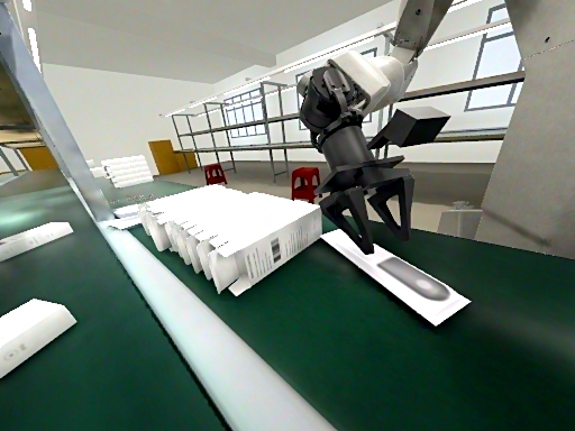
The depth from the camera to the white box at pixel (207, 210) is 35.5 cm.
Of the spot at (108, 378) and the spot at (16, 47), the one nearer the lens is the spot at (108, 378).
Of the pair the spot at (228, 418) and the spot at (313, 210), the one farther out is the spot at (313, 210).
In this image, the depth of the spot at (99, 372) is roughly 17.9 cm.
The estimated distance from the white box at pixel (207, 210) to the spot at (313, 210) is 20.3 cm.
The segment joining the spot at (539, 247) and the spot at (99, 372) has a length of 65.1 cm.
